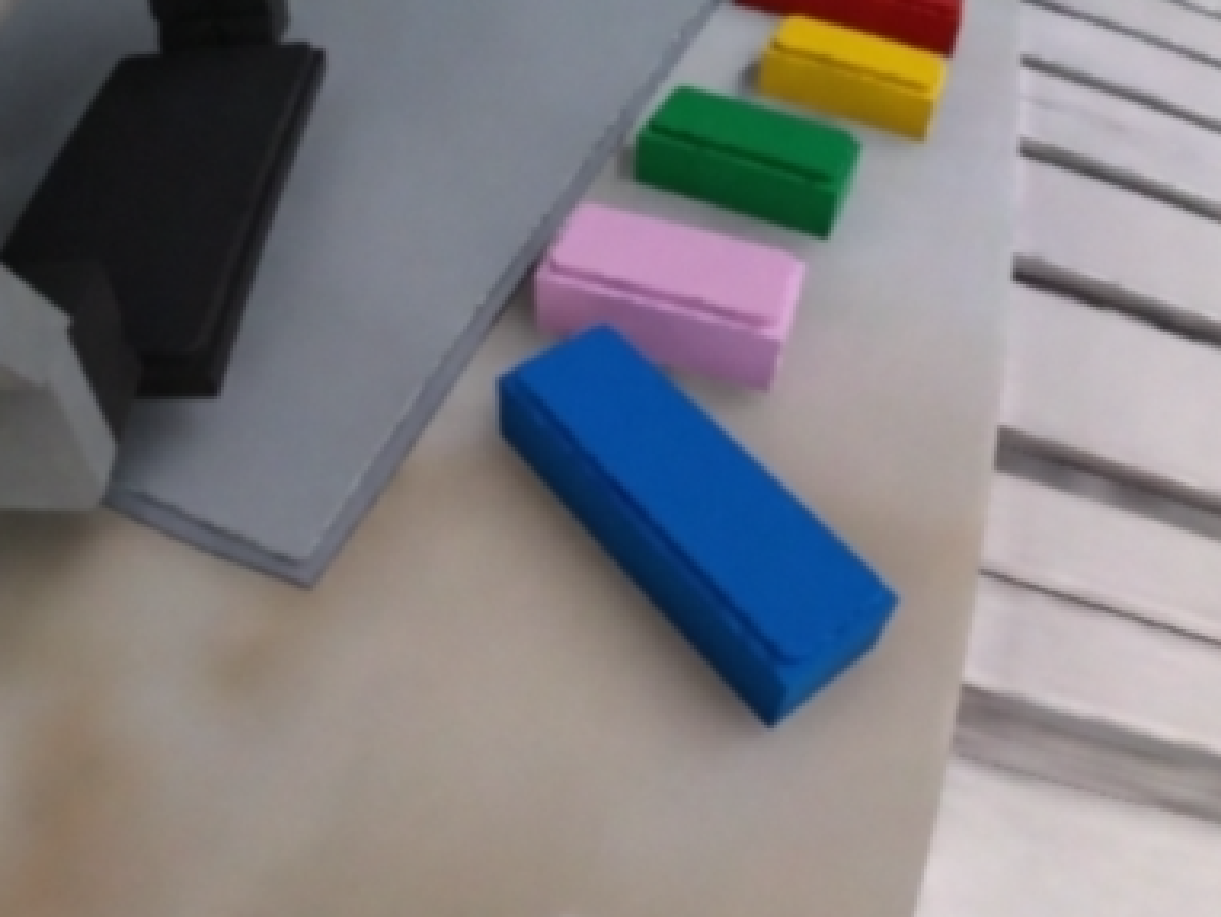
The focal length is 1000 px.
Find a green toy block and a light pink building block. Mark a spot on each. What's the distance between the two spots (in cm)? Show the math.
Green toy block: at (775, 170), depth ≈ 14.2 cm
Light pink building block: at (704, 301), depth ≈ 12.0 cm
Offset in the image plane ≈ 2.6 cm
Depth offset = 14.2 - 12.0 = 2.2 cm
Straight-line distance = √(offset in the image plane² + depth offset²) = √(2.6² + 2.2²) = 3.4 cm
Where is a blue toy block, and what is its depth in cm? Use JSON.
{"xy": [762, 567], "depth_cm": 9.5}
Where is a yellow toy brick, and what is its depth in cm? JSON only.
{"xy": [829, 59], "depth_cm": 16.4}
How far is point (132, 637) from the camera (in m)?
0.10
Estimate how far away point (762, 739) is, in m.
0.10
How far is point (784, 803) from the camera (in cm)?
9.0
